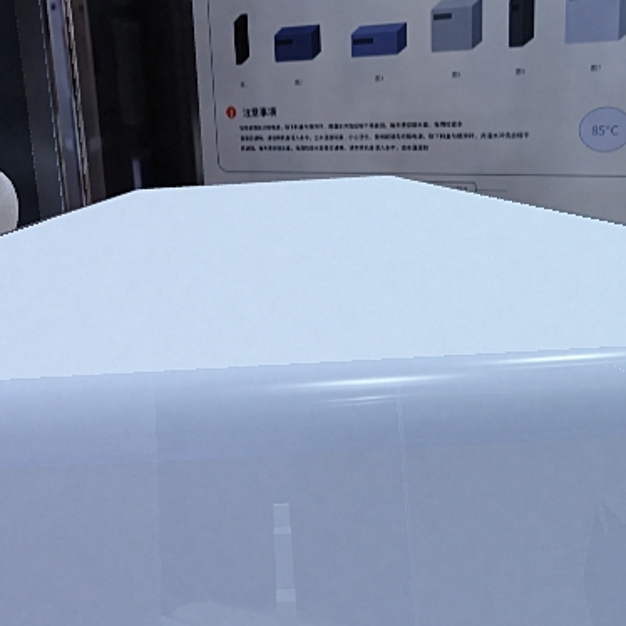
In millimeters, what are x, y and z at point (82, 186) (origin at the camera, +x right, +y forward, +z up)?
(-106, 415, 58)

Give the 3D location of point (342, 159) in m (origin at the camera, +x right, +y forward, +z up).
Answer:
(0.012, 0.394, 0.066)

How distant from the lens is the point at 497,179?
0.363 metres

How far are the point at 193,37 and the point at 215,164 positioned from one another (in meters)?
0.058

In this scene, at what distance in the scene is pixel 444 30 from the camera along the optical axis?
1.176 feet

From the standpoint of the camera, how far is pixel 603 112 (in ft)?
1.109

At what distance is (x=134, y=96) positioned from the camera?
0.431m

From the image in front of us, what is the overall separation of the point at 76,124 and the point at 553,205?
210 millimetres

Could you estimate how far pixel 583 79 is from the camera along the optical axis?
0.339 m

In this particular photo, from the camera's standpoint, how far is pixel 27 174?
1.376ft

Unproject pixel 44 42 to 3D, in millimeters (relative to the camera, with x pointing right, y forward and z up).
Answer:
(-116, 388, 117)

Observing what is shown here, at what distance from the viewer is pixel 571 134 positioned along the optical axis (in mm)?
345

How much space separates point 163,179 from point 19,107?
0.075 metres

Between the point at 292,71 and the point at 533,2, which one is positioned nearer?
the point at 533,2

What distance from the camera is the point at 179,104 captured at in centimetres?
42.8

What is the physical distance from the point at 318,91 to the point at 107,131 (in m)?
0.105

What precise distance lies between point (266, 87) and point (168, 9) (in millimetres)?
64

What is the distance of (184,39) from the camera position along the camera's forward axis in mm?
418

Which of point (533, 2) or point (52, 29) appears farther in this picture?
point (52, 29)

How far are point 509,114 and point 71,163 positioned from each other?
0.628 ft

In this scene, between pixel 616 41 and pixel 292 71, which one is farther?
pixel 292 71
